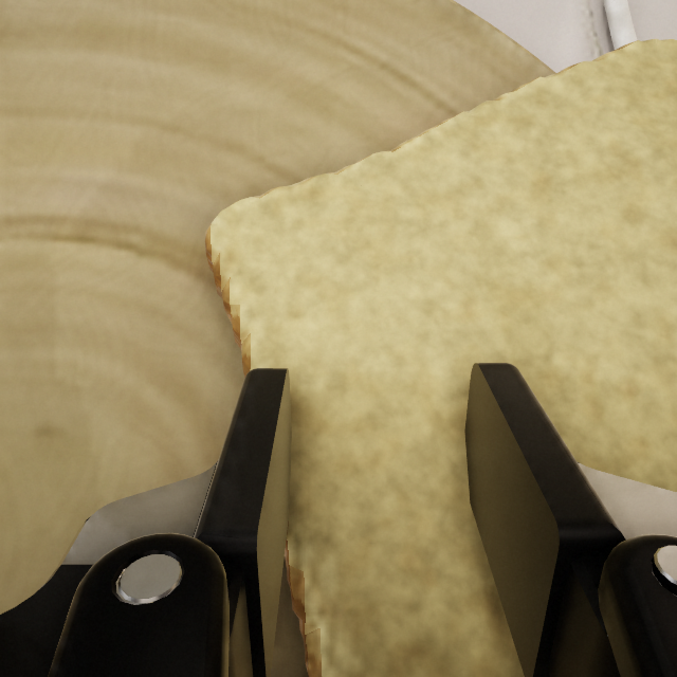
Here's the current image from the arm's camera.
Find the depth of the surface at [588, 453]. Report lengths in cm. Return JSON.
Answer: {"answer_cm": 9.1}
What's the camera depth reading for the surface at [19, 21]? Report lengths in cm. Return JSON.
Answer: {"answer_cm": 13.7}
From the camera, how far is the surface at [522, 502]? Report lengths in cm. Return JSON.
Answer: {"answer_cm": 6.4}
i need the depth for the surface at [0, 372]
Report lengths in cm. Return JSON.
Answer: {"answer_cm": 11.3}
